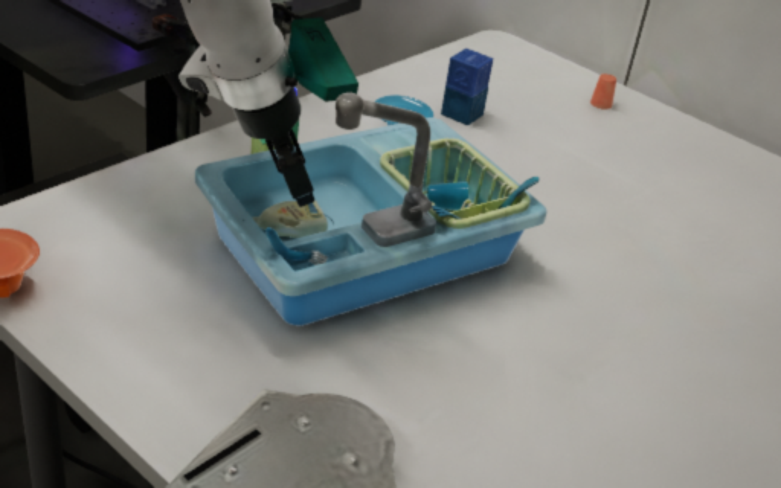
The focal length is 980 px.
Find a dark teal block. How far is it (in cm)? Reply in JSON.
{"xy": [470, 113], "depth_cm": 163.2}
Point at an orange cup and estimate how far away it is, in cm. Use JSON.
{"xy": [603, 96], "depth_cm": 174.4}
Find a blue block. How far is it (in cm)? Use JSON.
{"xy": [470, 66], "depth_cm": 158.8}
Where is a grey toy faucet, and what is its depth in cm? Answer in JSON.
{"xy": [383, 234], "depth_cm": 116.5}
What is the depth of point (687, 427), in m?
1.119
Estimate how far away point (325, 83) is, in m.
1.078
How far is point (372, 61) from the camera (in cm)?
229.2
